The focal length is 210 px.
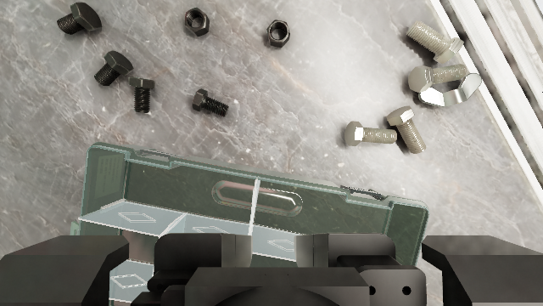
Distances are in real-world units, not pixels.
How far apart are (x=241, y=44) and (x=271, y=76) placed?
0.147 ft

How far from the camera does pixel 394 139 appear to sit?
210 mm

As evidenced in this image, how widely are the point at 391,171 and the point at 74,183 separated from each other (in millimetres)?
347

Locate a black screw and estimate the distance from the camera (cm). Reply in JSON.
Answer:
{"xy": [80, 12], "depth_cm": 19.6}

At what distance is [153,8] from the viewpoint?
216mm

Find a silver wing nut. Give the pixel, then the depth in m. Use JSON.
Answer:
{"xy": [445, 101], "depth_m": 0.207}

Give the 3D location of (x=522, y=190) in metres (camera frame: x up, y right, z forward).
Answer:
(-0.041, 0.272, 0.229)

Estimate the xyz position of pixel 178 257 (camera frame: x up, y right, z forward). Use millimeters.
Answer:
(-45, -40, 90)

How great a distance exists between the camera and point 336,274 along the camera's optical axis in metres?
0.061

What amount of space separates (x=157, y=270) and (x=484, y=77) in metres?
0.339

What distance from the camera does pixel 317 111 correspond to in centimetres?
22.3

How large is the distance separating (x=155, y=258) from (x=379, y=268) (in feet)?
0.290

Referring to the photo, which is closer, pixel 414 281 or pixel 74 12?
pixel 414 281

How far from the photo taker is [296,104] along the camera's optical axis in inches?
8.78

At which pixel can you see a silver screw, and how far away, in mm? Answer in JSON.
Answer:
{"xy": [433, 39], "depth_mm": 200}

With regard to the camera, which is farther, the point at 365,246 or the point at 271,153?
the point at 271,153

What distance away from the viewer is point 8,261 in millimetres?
67

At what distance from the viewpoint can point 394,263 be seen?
0.273 feet

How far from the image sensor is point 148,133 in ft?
0.744
